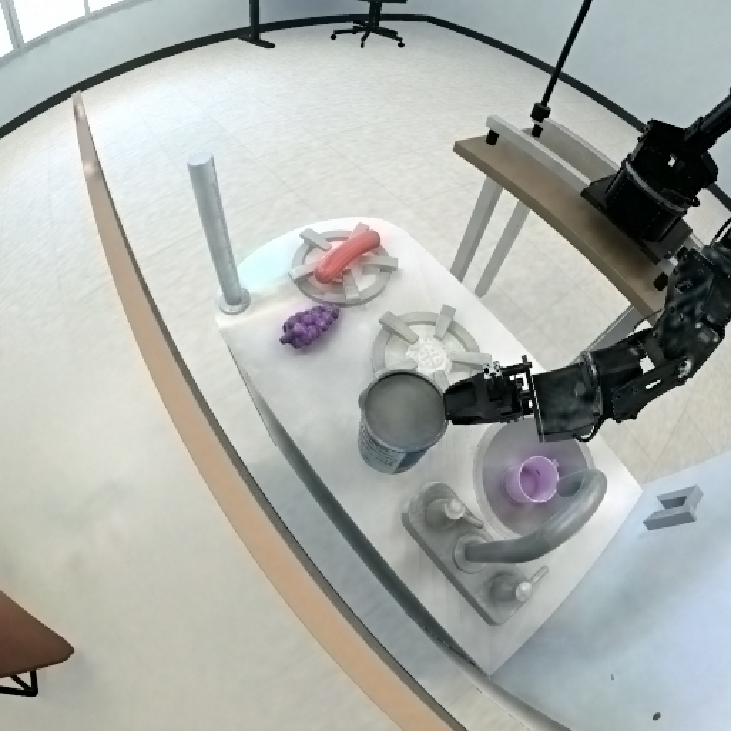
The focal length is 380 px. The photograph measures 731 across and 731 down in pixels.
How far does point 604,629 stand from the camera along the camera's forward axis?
0.212 meters

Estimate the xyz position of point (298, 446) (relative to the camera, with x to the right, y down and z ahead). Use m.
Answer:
(-0.067, 0.081, 0.369)

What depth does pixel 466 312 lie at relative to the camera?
0.466 meters

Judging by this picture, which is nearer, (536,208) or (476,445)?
(476,445)

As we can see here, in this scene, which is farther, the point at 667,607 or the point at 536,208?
the point at 536,208

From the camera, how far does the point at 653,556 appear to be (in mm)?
243

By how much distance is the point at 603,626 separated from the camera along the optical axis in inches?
8.55

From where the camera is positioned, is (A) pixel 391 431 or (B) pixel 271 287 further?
(B) pixel 271 287

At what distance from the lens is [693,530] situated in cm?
21.9

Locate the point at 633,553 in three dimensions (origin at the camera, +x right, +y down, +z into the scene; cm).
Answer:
(26.5, 18.6, 27.6)

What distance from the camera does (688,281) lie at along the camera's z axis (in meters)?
0.179

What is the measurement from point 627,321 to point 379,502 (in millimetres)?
526

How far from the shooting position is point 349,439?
37.7 centimetres

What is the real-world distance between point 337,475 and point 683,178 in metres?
0.514

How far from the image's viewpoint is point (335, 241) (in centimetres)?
50.4

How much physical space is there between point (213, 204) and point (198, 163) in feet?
0.151

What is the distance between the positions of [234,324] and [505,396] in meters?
0.321

